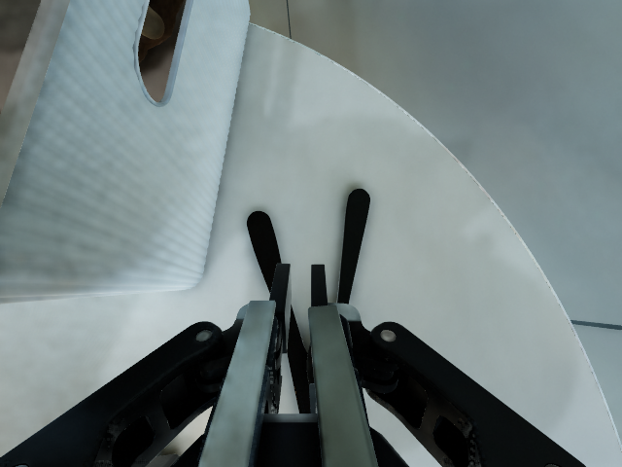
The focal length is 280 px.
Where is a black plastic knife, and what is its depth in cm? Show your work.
Position in the image: (268, 264)
Endpoints: (254, 254), (278, 247)
Apparent size = sqrt((278 - 254)^2 + (254 - 247)^2) = 25 px
Real size ≈ 1.9 cm
Depth = focal length * real size / apparent size = 280 * 1.9 / 25 = 21.3 cm
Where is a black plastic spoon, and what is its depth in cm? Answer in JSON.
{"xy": [356, 208], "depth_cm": 22.3}
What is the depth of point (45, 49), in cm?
7.3
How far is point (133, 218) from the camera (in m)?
0.124
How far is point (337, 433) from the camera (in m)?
0.060
